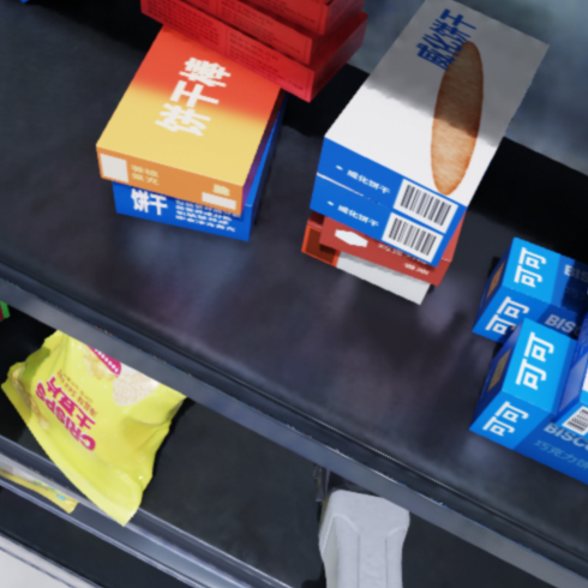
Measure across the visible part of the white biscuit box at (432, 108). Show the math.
Actual size ≈ 8.0 cm
Opposite edges: (368, 76), (500, 142)
Size in the image = √((500 − 368)² + (142 − 76)²) = 148 px
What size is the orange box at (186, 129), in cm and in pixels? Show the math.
Actual size ≈ 8.8 cm
Opposite edges: (123, 95), (257, 167)
Size in the image = √((257 − 123)² + (167 − 95)²) = 152 px
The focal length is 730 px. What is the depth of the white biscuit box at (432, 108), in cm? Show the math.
Depth = focal length × actual size / size in the image = 730 × 8.0 / 148 = 39.5 cm
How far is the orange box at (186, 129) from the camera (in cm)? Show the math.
Depth = focal length × actual size / size in the image = 730 × 8.8 / 152 = 42.3 cm
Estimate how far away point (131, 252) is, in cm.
44.3
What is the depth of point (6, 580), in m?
1.267
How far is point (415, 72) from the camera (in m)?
0.407
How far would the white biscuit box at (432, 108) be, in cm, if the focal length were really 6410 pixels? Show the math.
Depth = focal length × actual size / size in the image = 6410 × 8.0 / 148 = 346.5 cm
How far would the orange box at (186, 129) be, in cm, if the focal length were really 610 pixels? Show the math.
Depth = focal length × actual size / size in the image = 610 × 8.8 / 152 = 35.3 cm
